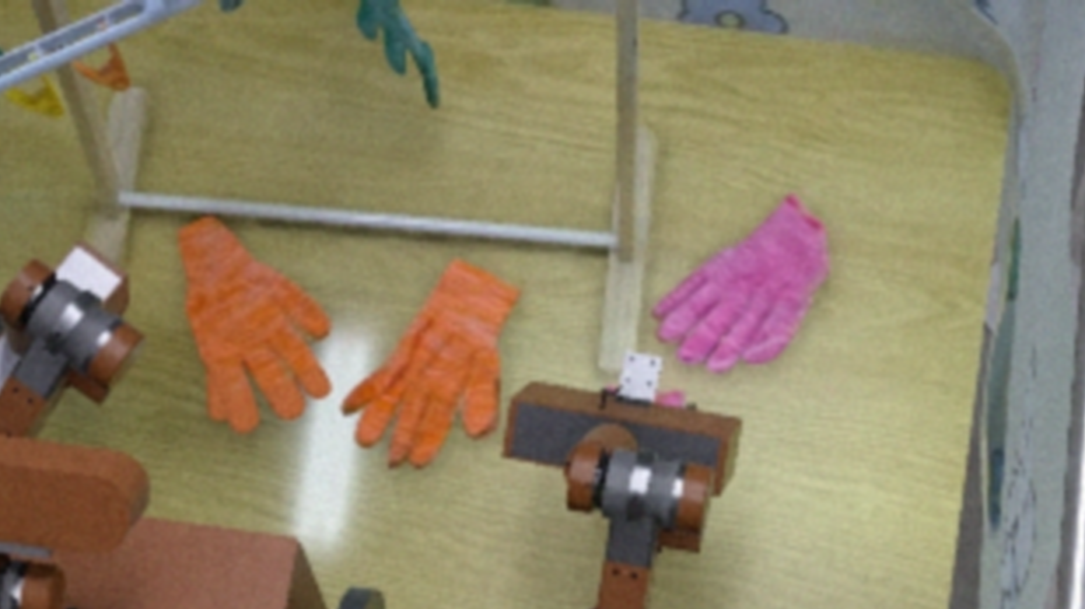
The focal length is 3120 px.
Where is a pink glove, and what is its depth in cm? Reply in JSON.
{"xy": [775, 285], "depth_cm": 253.3}
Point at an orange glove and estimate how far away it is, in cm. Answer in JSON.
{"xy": [260, 320], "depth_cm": 253.7}
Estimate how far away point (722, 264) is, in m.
2.543
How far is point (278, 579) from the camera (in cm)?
172.6
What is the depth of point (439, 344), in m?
2.525
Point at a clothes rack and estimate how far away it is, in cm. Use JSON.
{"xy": [113, 204], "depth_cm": 255.7}
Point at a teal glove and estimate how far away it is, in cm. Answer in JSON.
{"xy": [372, 15], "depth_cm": 247.6}
